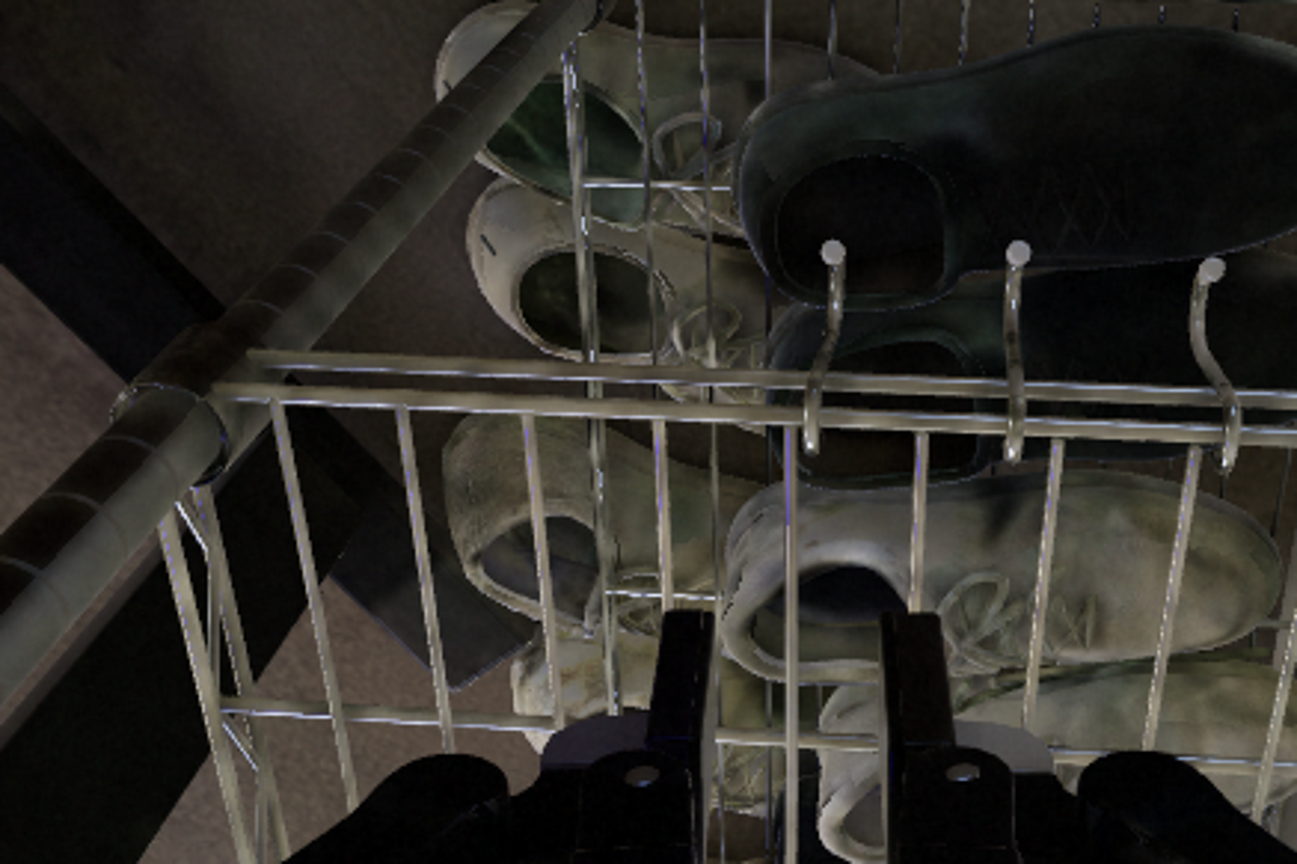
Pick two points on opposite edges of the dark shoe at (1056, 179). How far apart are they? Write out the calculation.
Actual size ~ 10.0 cm
Edge pixels: (1034, 45), (1072, 269)
Size in pixels = sqrt((1072 - 1034)**2 + (269 - 45)**2) = 227 px
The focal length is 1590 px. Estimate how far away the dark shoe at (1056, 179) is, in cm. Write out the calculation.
Depth = focal length * actual size / size in pixels = 1590 * 10.0 / 227 = 70.0 cm
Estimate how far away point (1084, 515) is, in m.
0.802
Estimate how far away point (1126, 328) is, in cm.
72.9
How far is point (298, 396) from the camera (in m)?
0.366
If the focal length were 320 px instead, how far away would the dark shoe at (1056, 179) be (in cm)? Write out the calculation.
Depth = focal length * actual size / size in pixels = 320 * 10.0 / 227 = 14.1 cm
